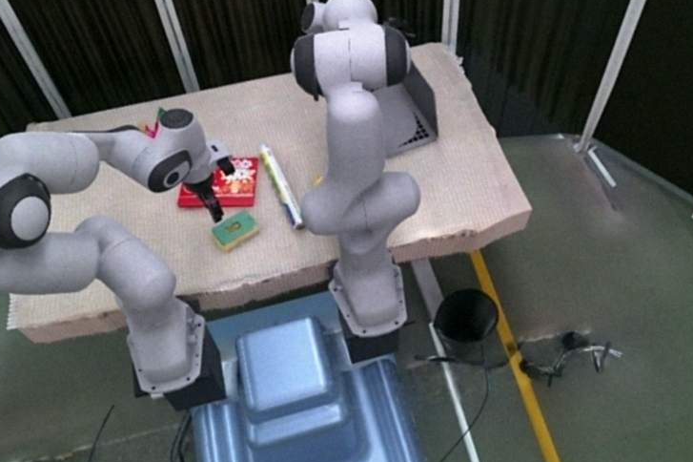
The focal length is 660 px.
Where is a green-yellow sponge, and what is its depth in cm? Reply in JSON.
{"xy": [240, 234], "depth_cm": 173.6}
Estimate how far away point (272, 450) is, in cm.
152.3
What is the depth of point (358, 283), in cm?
153.9
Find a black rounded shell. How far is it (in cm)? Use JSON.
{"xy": [465, 329], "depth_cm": 234.6}
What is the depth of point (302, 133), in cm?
197.8
